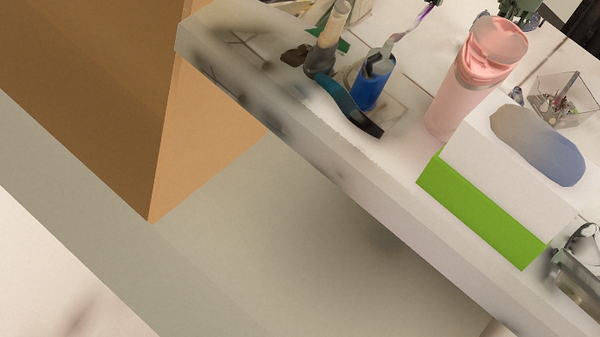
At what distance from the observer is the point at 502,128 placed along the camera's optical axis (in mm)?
1102

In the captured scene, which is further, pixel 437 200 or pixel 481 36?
pixel 437 200

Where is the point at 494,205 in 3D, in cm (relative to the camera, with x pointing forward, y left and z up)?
(116.8, -30.2, -5.8)

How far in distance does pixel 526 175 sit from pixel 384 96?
1.095ft

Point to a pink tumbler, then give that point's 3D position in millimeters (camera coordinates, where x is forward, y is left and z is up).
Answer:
(473,60), at (1170, -270, 168)

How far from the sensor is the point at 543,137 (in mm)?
1102

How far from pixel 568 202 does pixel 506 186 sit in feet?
0.315

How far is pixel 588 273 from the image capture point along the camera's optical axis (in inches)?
45.90

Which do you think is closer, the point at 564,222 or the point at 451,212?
the point at 564,222

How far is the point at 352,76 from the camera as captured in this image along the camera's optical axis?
1351 mm

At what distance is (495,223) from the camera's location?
118.3 cm

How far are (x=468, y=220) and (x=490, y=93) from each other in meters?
0.208

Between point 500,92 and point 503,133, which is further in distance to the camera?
point 500,92

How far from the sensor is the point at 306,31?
4.532ft

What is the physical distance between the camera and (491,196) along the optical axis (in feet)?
3.829

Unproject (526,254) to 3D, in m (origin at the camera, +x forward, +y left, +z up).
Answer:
(1.175, -0.354, -0.135)

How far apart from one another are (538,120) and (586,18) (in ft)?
3.491

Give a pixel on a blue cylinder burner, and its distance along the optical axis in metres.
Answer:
(366, 90), 1.265 metres

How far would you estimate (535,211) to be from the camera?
1126mm
